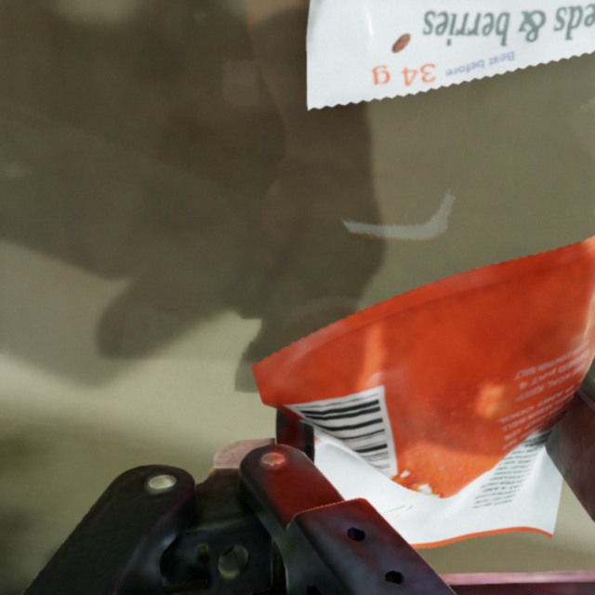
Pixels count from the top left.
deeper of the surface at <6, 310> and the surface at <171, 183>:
The surface at <6, 310>
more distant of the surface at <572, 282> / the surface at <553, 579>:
The surface at <572, 282>
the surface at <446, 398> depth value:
13.3 cm
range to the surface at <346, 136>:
17.5 cm
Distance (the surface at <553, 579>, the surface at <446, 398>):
4.4 cm
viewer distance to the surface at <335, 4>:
11.9 cm
